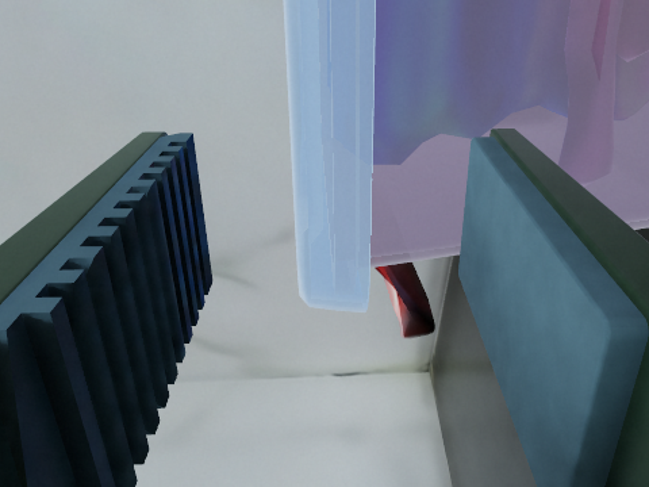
pixel (571, 325) distance to camera (cm): 4.5
viewer distance to pixel (160, 244) (cm): 6.5
greater camera distance (pixel (468, 418), pixel (422, 417)): pixel (422, 417)
